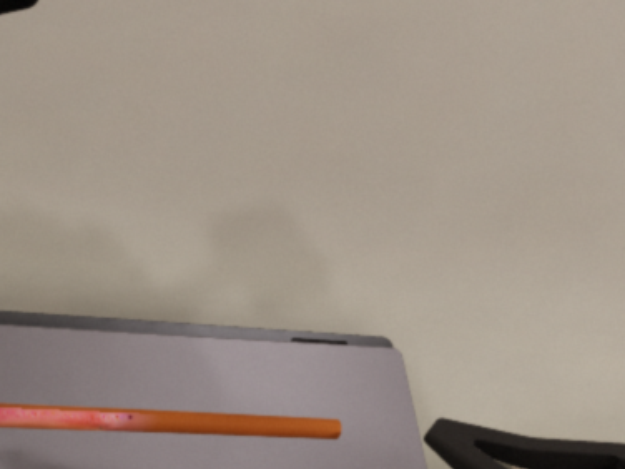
Compute the depth of the surface at (200, 419) in camera coordinates.
35.7 cm.

In terms of distance from the camera, does the orange pencil @ (12, 416) exceed the surface at (162, 355)? (yes/no)
No.

Estimate depth: the surface at (280, 464).
58.5 cm.

If I'm looking through this camera, how far away is the surface at (328, 393)?
62.4 cm.

